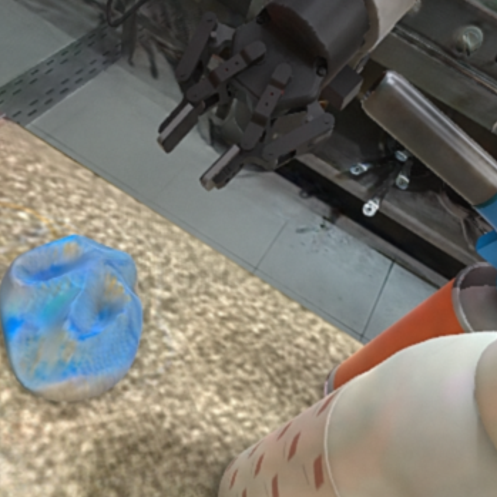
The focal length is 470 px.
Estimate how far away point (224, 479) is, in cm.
32.0
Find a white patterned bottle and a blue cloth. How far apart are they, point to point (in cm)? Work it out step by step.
White patterned bottle: at (436, 480), depth ~ 13.8 cm
Blue cloth: at (53, 342), depth ~ 32.0 cm
Offset across the image ~ 18.1 cm
Depth offset = 32.0 - 13.8 = 18.2 cm
Total distance = sqrt(offset across the image**2 + depth offset**2) = sqrt(18.1**2 + 18.2**2) = 25.7 cm
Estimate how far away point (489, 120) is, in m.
1.232
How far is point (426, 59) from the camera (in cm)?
120.0
